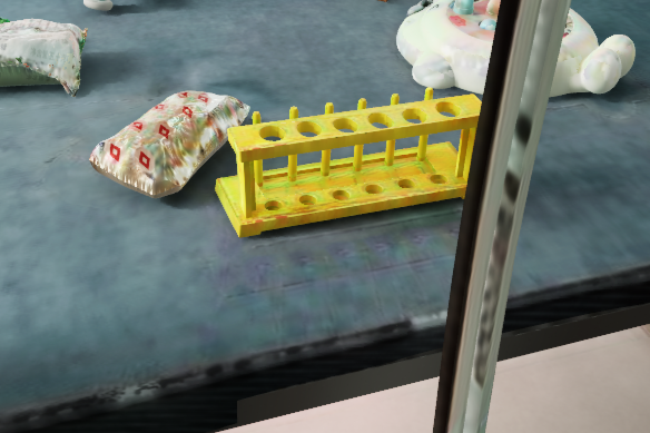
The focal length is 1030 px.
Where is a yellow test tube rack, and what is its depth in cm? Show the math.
Pixel: (308, 192)
Endpoints: (342, 112), (360, 213)
Size in the image = sqrt((360 - 342)**2 + (213 - 112)**2) = 103 px
Real size ~ 9.2 cm
Distance from the camera = focal length * real size / size in the image = 1030 * 9.2 / 103 = 92.0 cm
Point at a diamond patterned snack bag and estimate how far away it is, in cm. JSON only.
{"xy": [198, 128], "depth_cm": 94.8}
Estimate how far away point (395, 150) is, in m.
0.980
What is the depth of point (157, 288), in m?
0.827
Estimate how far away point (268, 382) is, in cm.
77.8
